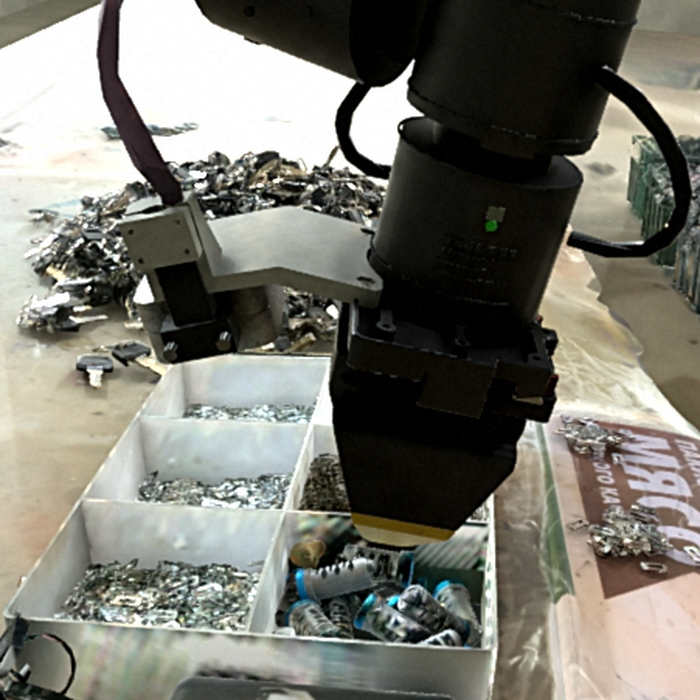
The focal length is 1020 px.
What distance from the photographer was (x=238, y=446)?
515 millimetres

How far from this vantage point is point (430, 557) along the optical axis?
1.411 feet

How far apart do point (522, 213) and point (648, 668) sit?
0.655 feet

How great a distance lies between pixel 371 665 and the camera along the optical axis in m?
0.353

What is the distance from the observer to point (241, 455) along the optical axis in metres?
0.517

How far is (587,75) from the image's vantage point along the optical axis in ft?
0.910

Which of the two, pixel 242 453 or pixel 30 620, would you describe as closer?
pixel 30 620

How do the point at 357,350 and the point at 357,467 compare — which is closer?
the point at 357,350

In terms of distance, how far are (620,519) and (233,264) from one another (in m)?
0.255

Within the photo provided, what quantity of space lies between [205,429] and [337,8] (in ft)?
0.874

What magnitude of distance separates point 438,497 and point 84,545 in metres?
0.188

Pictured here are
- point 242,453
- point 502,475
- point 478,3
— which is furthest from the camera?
point 242,453

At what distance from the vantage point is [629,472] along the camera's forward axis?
0.539 metres

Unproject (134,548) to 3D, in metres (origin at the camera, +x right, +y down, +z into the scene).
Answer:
(-0.094, 0.087, 0.446)

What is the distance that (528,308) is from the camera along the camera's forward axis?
31.4 cm

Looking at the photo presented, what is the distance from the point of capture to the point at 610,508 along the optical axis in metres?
0.489

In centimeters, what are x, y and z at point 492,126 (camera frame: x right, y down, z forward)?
(3.9, -6.0, 28.0)
